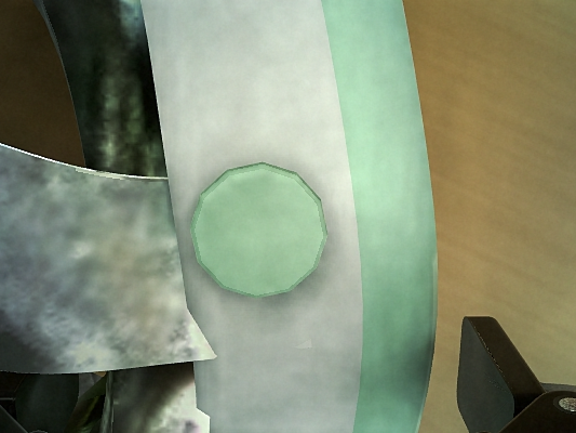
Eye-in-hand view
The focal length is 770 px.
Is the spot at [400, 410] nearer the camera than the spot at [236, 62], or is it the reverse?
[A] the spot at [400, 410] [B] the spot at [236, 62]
B
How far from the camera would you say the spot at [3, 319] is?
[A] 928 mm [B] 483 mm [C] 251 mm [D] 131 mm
D
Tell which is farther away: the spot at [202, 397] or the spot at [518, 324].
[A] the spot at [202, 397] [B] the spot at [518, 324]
B
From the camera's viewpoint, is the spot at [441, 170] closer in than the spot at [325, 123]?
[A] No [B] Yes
A
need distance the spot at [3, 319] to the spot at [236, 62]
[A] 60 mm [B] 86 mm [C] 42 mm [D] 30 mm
A
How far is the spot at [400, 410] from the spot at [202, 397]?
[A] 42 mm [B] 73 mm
A
